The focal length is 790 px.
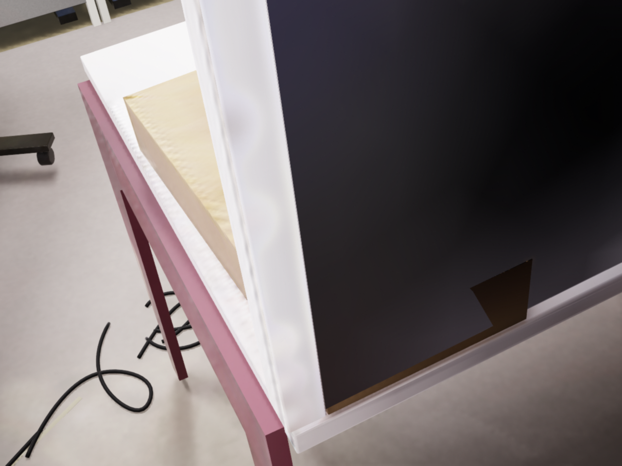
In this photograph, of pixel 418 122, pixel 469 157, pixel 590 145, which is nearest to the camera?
pixel 418 122

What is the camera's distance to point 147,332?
6.095 feet

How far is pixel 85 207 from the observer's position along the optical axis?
7.332 feet

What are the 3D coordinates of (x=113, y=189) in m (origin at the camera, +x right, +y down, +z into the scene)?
(-0.343, -0.076, 1.375)

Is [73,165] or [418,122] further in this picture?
[73,165]

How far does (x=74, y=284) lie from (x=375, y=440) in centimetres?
88.8

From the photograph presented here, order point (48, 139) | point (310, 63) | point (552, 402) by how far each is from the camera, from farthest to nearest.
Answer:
point (48, 139)
point (552, 402)
point (310, 63)

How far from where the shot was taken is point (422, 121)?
1.778ft

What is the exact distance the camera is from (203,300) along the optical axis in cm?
85.0

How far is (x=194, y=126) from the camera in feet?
3.00

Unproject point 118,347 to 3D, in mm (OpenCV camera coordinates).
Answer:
(-445, 266, 1832)

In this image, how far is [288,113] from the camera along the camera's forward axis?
1.599 ft

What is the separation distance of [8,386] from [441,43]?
61.13 inches

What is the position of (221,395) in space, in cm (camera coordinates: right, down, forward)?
(-19.2, 35.0, 170.2)

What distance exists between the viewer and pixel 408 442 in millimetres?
1572

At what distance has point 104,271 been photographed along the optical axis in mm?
2029

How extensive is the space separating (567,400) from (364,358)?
1077 mm

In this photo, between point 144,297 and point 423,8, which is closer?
point 423,8

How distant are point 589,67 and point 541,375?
1184 millimetres

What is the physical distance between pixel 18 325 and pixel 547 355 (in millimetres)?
1236

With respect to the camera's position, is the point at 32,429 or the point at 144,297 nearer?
the point at 32,429

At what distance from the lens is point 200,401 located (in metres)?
1.70

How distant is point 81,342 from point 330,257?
141.1 cm
